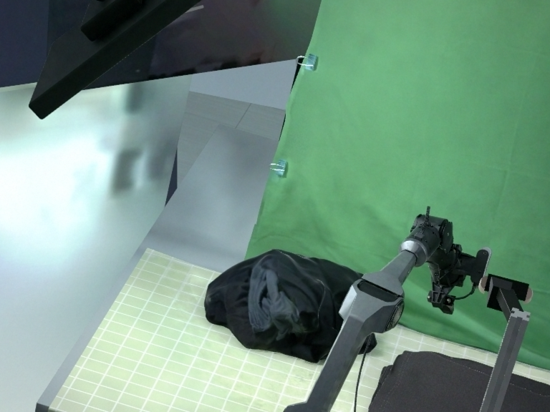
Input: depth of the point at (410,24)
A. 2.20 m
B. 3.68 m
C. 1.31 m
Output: B
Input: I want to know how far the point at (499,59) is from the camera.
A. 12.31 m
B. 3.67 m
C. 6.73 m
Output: B
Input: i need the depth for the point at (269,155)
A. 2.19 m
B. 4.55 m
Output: B
